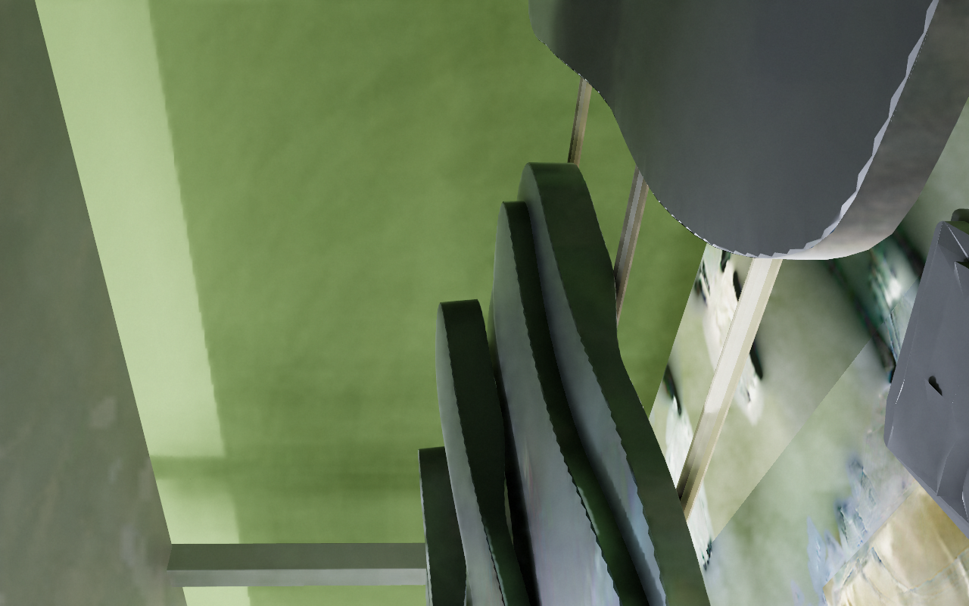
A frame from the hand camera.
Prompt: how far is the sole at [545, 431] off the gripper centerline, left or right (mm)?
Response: Right: 28 millimeters

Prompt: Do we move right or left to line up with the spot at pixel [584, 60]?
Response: Right

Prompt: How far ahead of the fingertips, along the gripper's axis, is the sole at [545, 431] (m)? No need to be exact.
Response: Roughly 0.14 meters

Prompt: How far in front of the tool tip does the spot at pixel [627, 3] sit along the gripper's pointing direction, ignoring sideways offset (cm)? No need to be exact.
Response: Roughly 15 centimeters

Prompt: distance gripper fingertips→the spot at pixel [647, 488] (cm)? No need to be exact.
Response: Roughly 11 centimeters

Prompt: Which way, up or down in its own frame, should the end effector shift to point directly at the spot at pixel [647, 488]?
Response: Down

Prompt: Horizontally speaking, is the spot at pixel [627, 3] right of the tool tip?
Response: Yes

